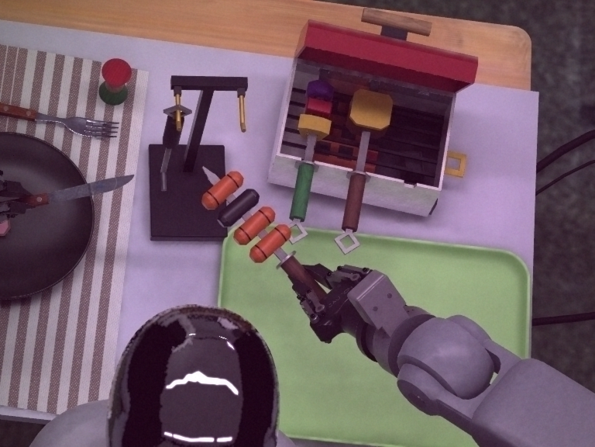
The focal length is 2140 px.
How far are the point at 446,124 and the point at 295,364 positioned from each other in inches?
13.51

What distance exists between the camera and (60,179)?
2.547 metres

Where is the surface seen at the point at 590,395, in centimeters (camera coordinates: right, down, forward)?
(28.5, 16.7, 208.7)

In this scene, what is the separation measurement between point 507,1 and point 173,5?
925mm

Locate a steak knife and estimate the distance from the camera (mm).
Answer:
[50, 198], 2416 mm

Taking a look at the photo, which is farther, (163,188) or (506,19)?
(506,19)

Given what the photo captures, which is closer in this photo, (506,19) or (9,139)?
(9,139)

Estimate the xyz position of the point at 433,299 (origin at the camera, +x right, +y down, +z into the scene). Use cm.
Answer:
(16.3, 9.2, 257.3)

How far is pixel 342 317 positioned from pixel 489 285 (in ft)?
1.168

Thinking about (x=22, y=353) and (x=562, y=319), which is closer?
(x=22, y=353)

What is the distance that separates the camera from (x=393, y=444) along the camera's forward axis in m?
2.494

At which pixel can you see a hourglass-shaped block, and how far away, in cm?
(115, 96), 259.2 cm

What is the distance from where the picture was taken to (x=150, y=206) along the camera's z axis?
255.0 cm

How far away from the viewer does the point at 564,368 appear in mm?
3242

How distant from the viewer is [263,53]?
8.810ft

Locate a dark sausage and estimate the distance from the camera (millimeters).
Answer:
(232, 213), 2407 millimeters

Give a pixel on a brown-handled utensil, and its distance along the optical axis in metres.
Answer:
(365, 112), 2.544 metres

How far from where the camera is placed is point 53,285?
2488 millimetres

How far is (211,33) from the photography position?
268.5 cm

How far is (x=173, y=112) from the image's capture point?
7.701 ft

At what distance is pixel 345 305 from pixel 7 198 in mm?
481

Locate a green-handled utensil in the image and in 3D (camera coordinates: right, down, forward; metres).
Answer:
(301,188), at (0.005, -0.041, 2.505)
